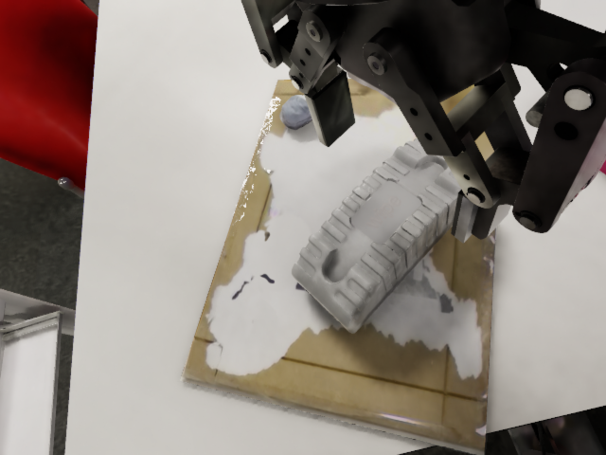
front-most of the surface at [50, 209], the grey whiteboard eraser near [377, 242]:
The grey whiteboard eraser near [377, 242]
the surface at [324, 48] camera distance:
123 mm
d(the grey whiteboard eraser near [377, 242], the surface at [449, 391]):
105 mm
